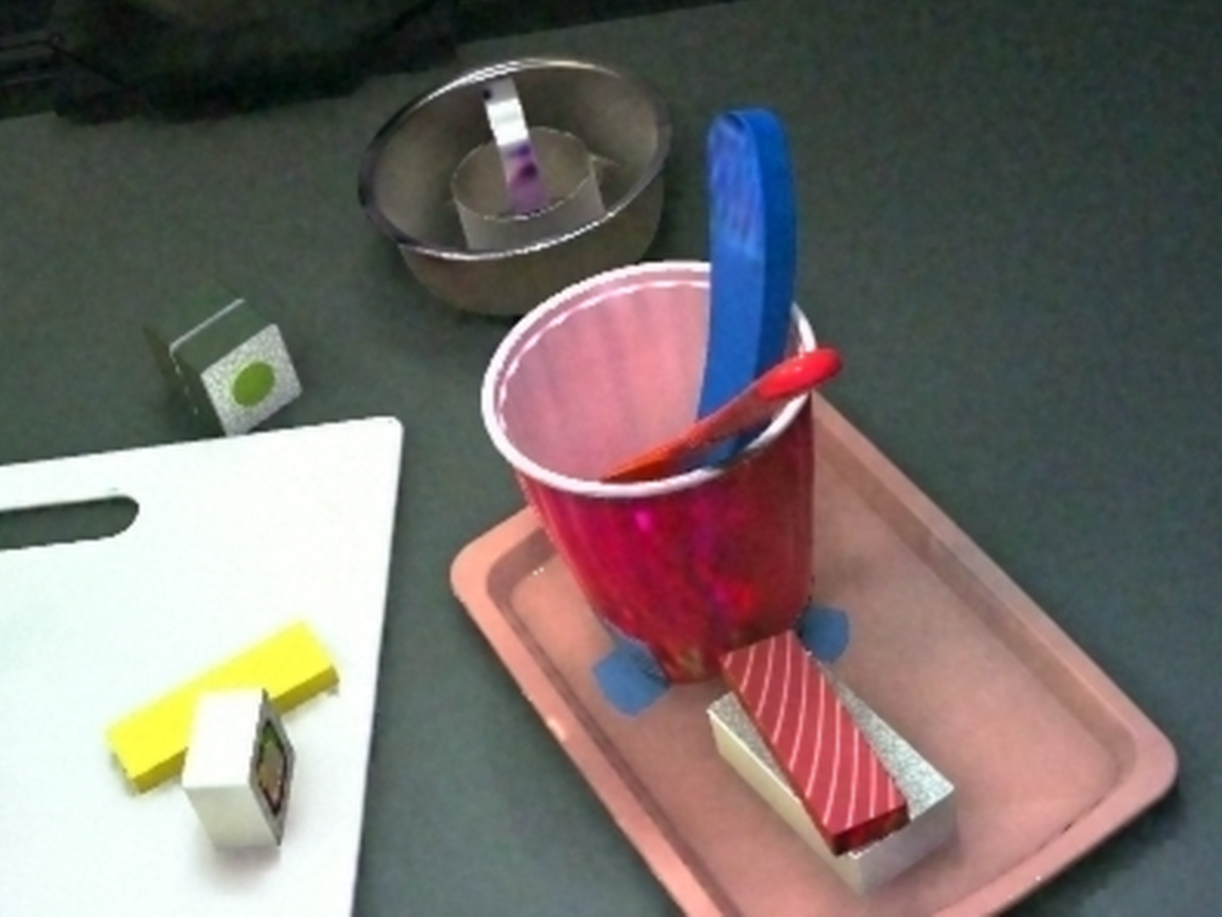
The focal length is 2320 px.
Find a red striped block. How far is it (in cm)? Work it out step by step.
Position in the image: (806, 705)
Edge pixels: (778, 764), (851, 719)
Size in pixels = sqrt((851 - 778)^2 + (764 - 719)^2) = 86 px
Actual size ≈ 2.5 cm
Depth = focal length * actual size / size in pixels = 2320 * 2.5 / 86 = 67.4 cm
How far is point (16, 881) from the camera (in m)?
0.736
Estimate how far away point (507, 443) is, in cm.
67.2
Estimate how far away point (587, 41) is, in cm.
100.5
